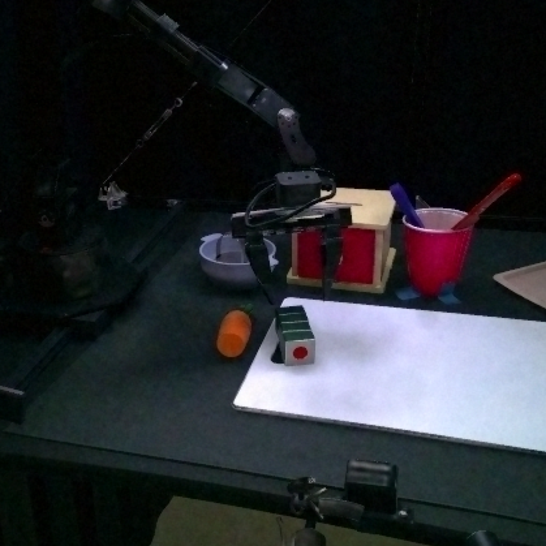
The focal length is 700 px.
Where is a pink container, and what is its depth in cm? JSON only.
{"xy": [433, 250], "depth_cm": 96.7}
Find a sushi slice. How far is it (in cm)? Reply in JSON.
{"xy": [292, 344], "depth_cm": 84.2}
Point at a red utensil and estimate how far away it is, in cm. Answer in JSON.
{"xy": [499, 190], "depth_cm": 87.6}
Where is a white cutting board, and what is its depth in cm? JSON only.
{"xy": [369, 349], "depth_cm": 88.3}
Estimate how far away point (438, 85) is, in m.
1.178
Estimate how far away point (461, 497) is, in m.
0.656
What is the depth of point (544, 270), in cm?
107.1
